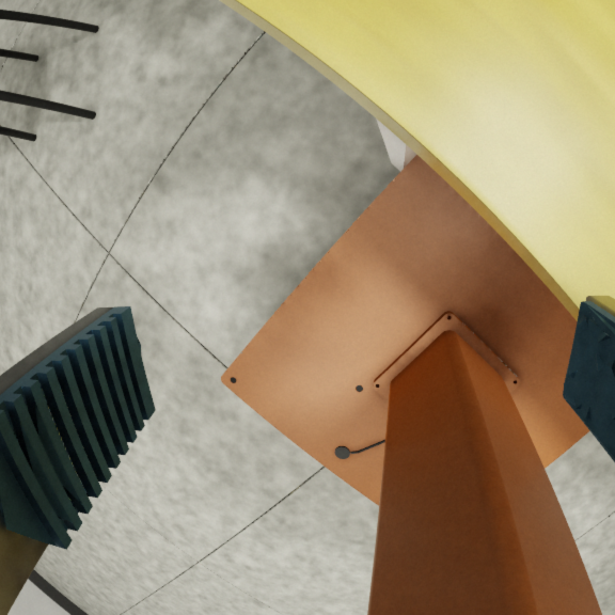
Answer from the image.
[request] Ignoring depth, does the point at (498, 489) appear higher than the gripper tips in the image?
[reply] No
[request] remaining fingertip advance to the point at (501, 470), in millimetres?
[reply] 163
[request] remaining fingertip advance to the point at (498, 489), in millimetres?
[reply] 136
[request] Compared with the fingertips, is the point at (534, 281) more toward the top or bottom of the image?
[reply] Top
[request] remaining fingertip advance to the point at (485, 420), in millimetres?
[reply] 239
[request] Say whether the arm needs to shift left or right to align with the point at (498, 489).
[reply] right
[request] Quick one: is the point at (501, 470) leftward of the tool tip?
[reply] No
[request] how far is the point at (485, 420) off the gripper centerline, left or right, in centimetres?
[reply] right by 12.8
